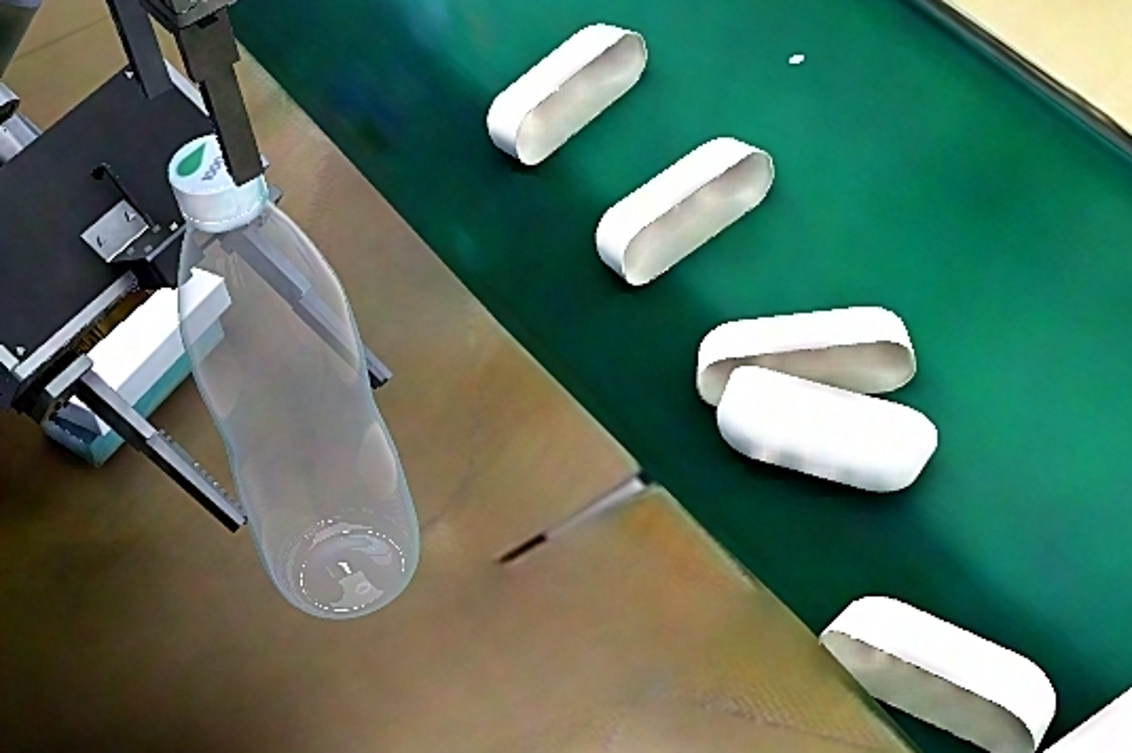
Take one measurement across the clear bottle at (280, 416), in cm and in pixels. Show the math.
True size ≈ 6.7 cm
Edges: (222, 436), (369, 387)
Size in the image = √((369 − 222)² + (436 − 387)²) = 155 px
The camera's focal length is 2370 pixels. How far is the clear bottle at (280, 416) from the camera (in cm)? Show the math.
Distance from the camera = focal length × true size ÷ size in the image = 2370 × 6.7 ÷ 155 = 102.4 cm
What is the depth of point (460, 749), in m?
1.063
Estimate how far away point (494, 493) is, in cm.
116.6
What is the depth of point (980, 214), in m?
1.293
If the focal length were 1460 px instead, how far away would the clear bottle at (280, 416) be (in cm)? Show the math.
Distance from the camera = focal length × true size ÷ size in the image = 1460 × 6.7 ÷ 155 = 63.1 cm
